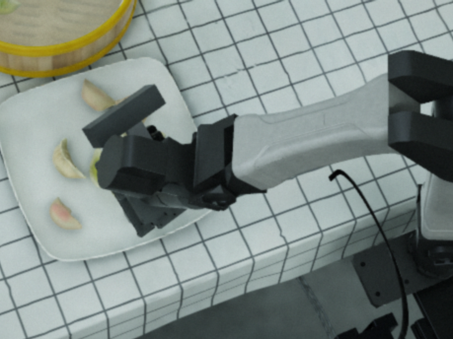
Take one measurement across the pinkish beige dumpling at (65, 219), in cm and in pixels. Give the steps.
True size ≈ 4.1 cm
Opposite edges: (51, 204), (74, 229)
Size in the image = √((74 − 51)² + (229 − 204)²) = 34 px
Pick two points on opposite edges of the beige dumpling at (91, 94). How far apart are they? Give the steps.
True size ≈ 4.1 cm
Opposite edges: (81, 87), (108, 107)
Size in the image = √((108 − 81)² + (107 − 87)²) = 34 px
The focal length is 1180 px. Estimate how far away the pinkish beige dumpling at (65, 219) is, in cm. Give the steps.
Distance from the camera = focal length × true size ÷ size in the image = 1180 × 4.1 ÷ 34 = 142.3 cm
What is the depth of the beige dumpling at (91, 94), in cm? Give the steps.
Distance from the camera = focal length × true size ÷ size in the image = 1180 × 4.1 ÷ 34 = 142.3 cm
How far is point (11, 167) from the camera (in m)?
1.417
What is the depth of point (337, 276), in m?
2.238
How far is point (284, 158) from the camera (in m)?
1.120
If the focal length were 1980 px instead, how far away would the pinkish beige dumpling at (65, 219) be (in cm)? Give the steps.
Distance from the camera = focal length × true size ÷ size in the image = 1980 × 4.1 ÷ 34 = 238.8 cm
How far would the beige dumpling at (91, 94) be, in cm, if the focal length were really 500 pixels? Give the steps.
Distance from the camera = focal length × true size ÷ size in the image = 500 × 4.1 ÷ 34 = 60.3 cm
